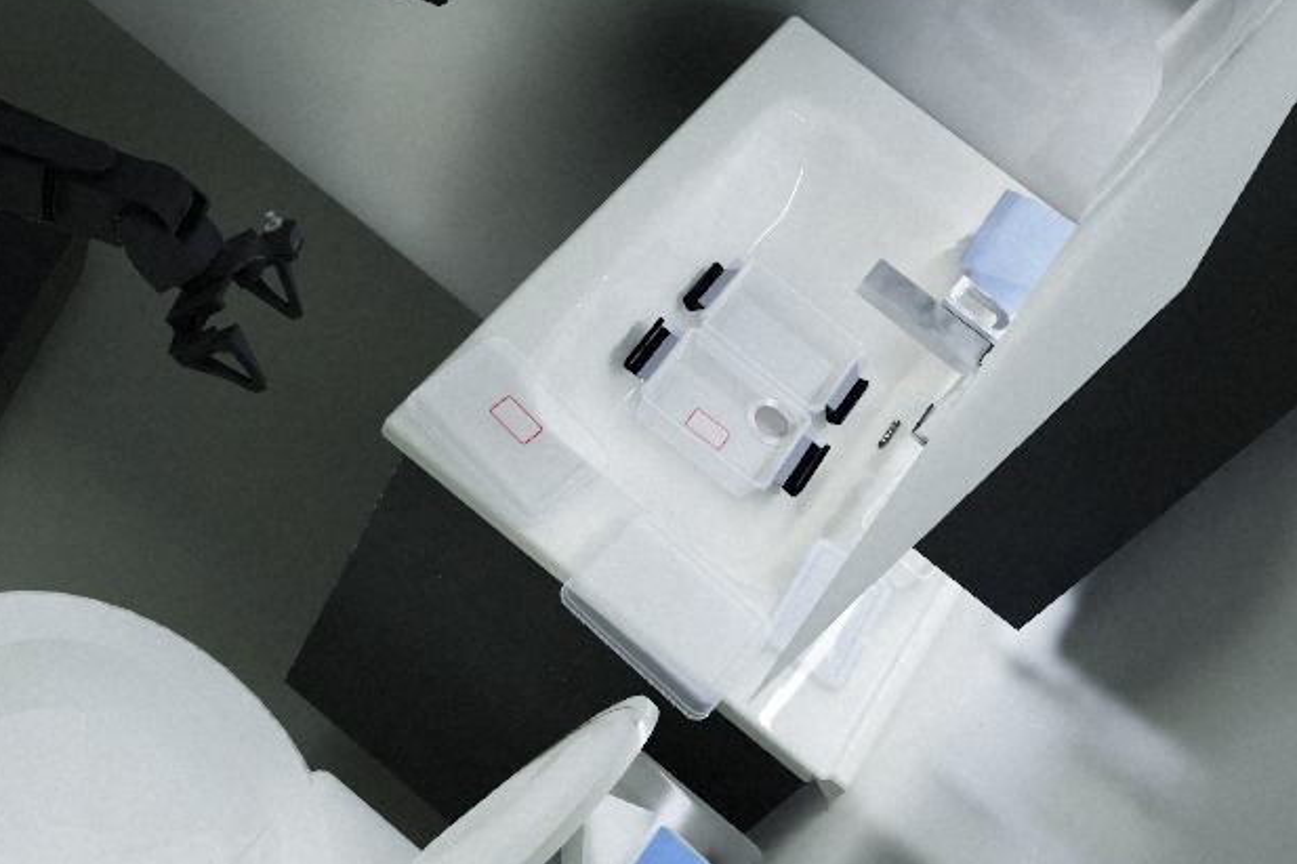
<question>Before I do anything, I need to know how wide the clear lid at 715,646 is. Reply in plain English.</question>
<answer>The span of the clear lid at 715,646 from edge to edge is 0.16m.</answer>
<question>Depth estimate for the white oval slab at 526,810, please. Reply in plain English.</question>
<answer>From the look of it, the white oval slab at 526,810 is 1.49m from the camera.</answer>
<question>depth from camera for the clear container at 696,377
Reply in plain English.</question>
<answer>The depth of the clear container at 696,377 is 1.94m.</answer>
<question>Determine the length of the clear container at 696,377. Reply in plain English.</question>
<answer>Physically, the clear container at 696,377 is about 0.22m in length.</answer>
